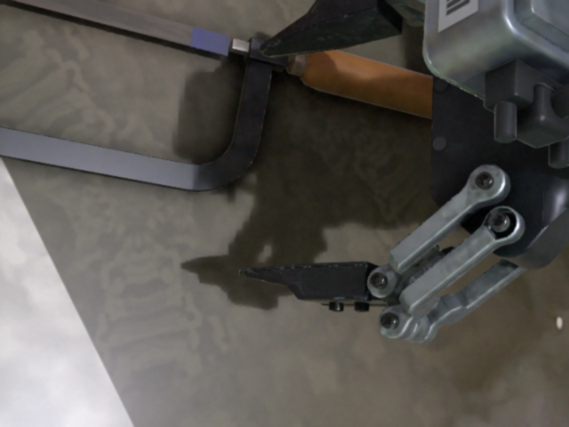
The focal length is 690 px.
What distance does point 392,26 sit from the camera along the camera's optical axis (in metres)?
0.256

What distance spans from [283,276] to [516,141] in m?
0.091

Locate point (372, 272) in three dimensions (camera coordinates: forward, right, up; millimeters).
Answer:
(219, 28, -19)

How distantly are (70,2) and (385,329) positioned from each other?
8.82 inches

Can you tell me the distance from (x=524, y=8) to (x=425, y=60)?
2.5 centimetres

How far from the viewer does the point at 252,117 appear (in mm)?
355

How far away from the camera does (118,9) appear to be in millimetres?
337

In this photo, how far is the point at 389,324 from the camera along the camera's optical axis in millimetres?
208

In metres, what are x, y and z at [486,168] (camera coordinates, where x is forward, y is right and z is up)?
(0.197, 0.058, 0.013)

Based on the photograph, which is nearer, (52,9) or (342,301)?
(342,301)

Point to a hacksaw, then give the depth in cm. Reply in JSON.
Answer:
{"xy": [63, 155], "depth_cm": 31.9}

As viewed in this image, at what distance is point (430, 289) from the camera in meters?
0.198

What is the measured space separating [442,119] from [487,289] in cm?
5.6

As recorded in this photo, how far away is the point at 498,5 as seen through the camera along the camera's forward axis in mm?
136

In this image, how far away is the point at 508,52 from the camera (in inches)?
5.56

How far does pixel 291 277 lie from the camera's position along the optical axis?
24.0cm

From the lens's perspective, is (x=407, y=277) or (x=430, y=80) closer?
(x=407, y=277)
